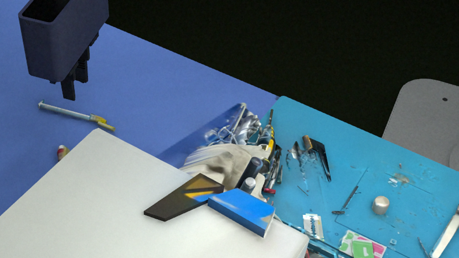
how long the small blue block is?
6.2 cm

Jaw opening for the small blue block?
3.2 cm

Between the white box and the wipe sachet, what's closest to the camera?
the white box

